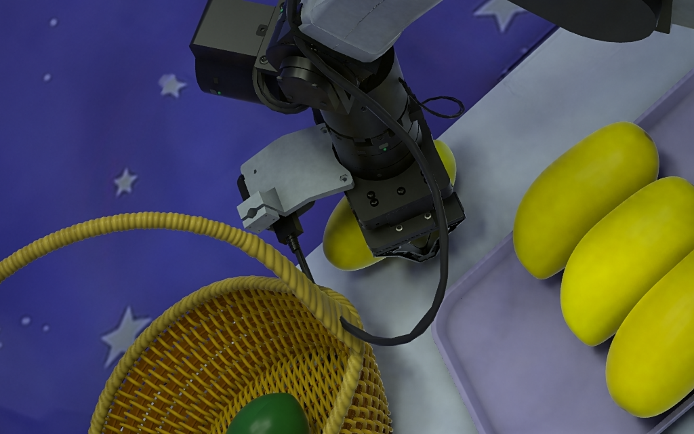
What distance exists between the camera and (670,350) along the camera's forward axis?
1.092 meters

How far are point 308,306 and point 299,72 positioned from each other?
0.170 metres

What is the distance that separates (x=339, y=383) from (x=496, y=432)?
0.148 m

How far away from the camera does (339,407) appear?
1.207m

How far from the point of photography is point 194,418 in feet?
4.601

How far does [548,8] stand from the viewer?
3.035 ft

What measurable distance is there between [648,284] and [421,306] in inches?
8.75

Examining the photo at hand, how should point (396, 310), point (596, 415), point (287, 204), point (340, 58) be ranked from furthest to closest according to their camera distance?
point (396, 310), point (287, 204), point (596, 415), point (340, 58)

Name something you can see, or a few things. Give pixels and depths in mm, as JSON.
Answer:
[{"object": "wicker handbasket", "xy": [326, 305], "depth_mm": 1213}]

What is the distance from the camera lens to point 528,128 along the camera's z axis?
1335 mm

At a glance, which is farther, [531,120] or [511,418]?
[531,120]

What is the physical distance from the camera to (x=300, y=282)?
119.7 cm

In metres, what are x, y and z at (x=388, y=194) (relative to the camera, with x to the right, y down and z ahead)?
(0.027, -0.015, 1.249)

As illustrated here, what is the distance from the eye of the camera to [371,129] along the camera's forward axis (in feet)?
3.934

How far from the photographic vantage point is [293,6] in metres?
1.076

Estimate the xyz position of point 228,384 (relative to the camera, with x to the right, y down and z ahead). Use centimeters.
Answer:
(-8.6, 12.2, 139.9)

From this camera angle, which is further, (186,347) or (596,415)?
(186,347)

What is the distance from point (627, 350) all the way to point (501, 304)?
0.175 m
